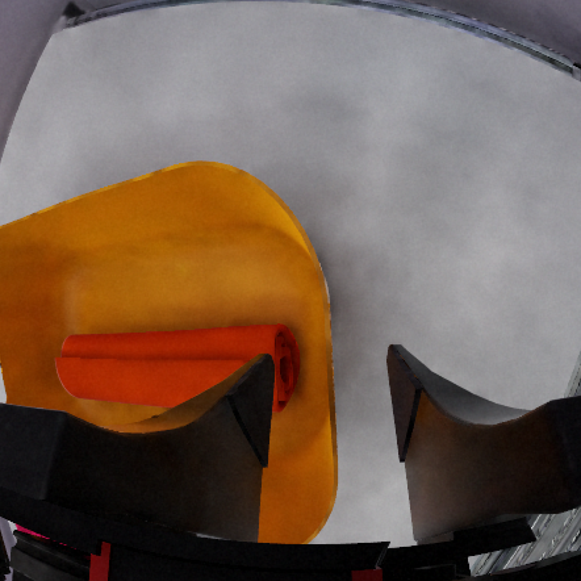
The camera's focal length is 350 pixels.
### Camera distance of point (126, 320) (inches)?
11.9 inches

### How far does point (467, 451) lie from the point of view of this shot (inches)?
2.1 inches

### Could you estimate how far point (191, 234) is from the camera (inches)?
10.5 inches

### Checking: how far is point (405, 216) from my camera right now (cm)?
24.5 centimeters

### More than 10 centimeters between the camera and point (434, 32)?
Yes

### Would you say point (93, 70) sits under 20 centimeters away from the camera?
No

